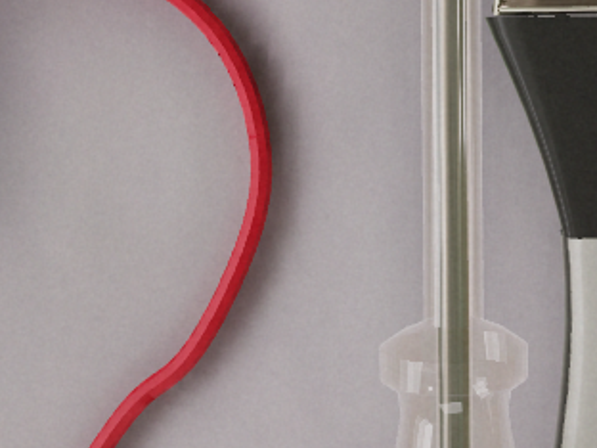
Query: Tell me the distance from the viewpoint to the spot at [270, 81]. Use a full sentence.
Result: The spot at [270, 81] appears at a camera distance of 6.9 inches.
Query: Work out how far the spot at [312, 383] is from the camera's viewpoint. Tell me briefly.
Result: The spot at [312, 383] sits 7.1 inches from the camera.
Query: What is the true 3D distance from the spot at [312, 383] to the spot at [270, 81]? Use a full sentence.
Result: The actual distance between the spot at [312, 383] and the spot at [270, 81] is close to 1.7 inches.
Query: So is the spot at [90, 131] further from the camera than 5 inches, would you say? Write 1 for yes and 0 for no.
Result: 1
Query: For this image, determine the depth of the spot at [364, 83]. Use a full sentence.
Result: By my estimate, the spot at [364, 83] is 6.8 inches from the camera.
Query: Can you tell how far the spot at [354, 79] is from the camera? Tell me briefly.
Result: The spot at [354, 79] is at a depth of 6.8 inches.
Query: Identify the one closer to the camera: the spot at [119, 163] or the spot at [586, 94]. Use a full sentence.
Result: Of the spot at [586, 94] and the spot at [119, 163], the one nearer the lens is the spot at [586, 94].
